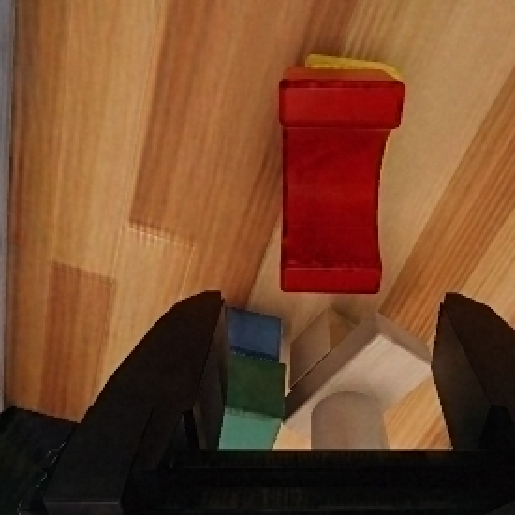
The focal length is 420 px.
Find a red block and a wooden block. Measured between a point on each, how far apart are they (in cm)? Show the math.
Red block: at (332, 203), depth ≈ 12.8 cm
Wooden block: at (324, 341), depth ≈ 17.8 cm
Gap in the image plane ≈ 5.4 cm
Depth gap = 17.8 - 12.8 = 5.0 cm
Straight-line distance = √(gap in the image plane² + depth gap²) = √(5.4² + 5.0²) = 7.4 cm
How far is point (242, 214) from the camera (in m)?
0.176
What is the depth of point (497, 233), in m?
0.178
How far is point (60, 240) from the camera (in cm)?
18.2
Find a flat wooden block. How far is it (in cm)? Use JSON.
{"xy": [377, 364], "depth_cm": 15.4}
